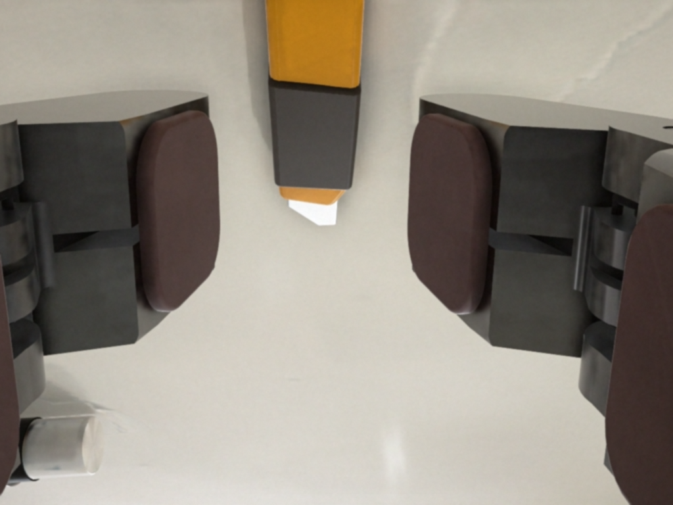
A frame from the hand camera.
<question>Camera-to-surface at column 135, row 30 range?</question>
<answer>15.2 centimeters.</answer>
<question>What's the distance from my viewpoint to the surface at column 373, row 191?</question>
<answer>19.8 centimeters.</answer>
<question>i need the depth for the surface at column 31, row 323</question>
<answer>10.3 centimeters.</answer>
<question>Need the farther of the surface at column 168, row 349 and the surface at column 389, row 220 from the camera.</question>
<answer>The surface at column 168, row 349.</answer>
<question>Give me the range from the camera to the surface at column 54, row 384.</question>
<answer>30.5 centimeters.</answer>
